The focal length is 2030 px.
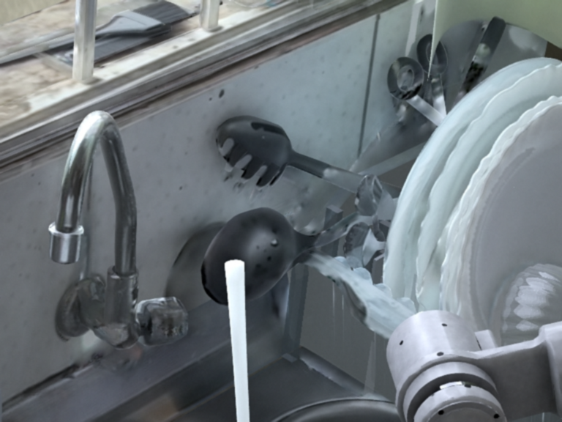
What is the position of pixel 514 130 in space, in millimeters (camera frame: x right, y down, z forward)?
(175, -60, 1519)

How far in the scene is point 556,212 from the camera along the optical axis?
160.9 cm

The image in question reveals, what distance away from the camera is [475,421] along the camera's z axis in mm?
1231

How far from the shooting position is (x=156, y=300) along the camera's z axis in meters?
1.505

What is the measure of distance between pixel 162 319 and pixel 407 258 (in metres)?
0.210

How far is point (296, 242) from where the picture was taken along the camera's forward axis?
1.591 m

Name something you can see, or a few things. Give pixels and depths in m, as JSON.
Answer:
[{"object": "chrome tap spout", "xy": [86, 139], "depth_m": 1.272}, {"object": "tap knob", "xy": [160, 318], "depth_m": 1.494}, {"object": "black pasta server", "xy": [241, 134], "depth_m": 1.553}, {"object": "dark grey brush", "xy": [143, 16], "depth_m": 1.582}, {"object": "dark grey utensil", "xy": [481, 57], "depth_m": 1.746}]

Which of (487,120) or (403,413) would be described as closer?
(403,413)

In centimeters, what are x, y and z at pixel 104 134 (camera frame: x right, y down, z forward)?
(-11.5, -5.0, 131.8)

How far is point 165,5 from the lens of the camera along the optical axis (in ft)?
5.271

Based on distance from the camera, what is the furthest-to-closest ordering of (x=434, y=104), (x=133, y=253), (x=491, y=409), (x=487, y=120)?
(x=434, y=104)
(x=487, y=120)
(x=133, y=253)
(x=491, y=409)

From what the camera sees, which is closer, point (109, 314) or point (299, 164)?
point (109, 314)

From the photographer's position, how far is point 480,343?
131.5cm

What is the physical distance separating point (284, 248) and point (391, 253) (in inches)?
3.26

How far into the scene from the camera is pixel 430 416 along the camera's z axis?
1.230 m

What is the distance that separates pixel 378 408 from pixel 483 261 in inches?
6.04

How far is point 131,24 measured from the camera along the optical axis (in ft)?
5.138

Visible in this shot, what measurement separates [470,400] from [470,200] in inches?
11.82
